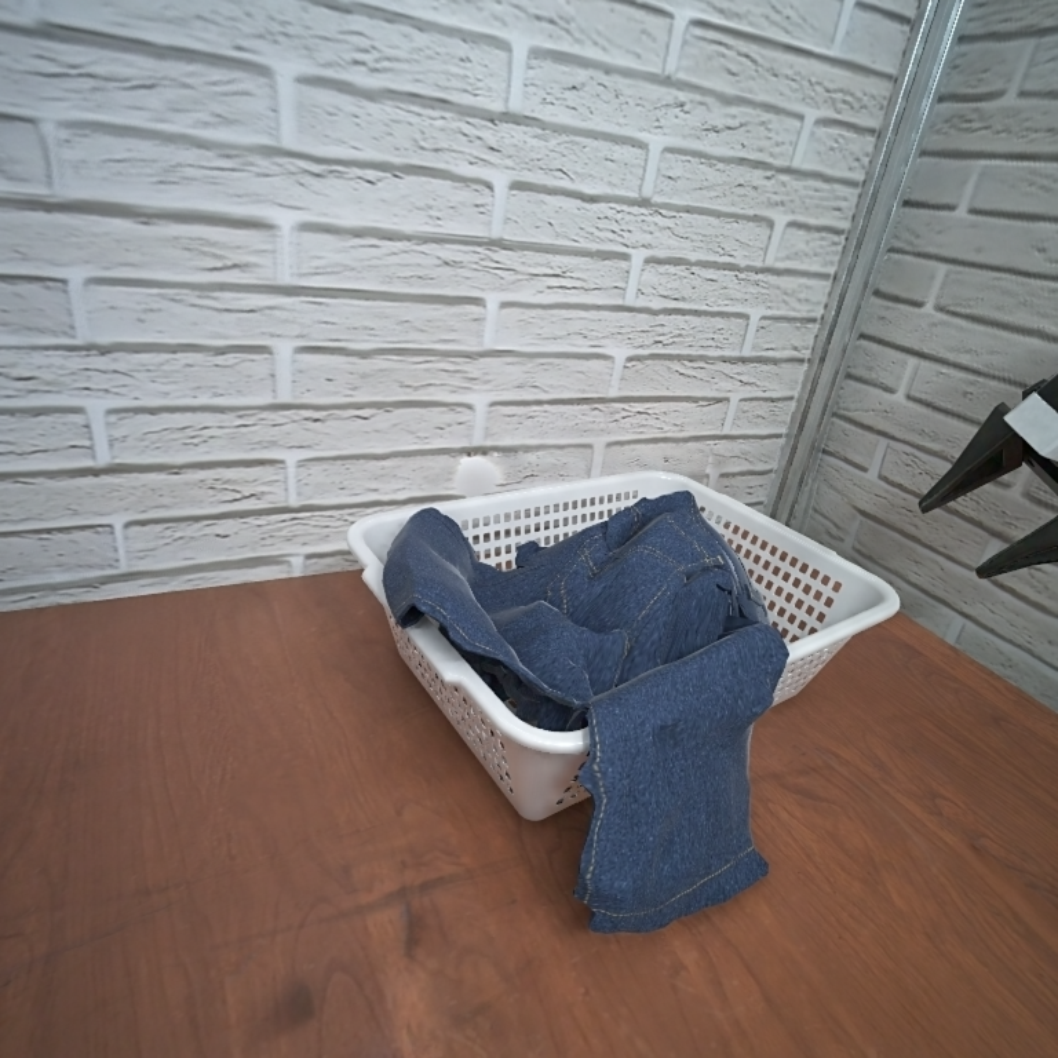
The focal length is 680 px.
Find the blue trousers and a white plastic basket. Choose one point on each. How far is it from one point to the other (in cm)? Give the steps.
Blue trousers: pixel (668, 689), depth ≈ 36.0 cm
White plastic basket: pixel (543, 784), depth ≈ 37.9 cm
Offset across the image ≈ 8.7 cm
Depth offset = 37.9 − 36.0 = 1.9 cm
Straight-line distance = √(offset across the image² + depth offset²) = √(8.7² + 1.9²) = 8.9 cm
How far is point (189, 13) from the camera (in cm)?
42.8
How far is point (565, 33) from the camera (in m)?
0.529
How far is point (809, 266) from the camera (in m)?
0.745
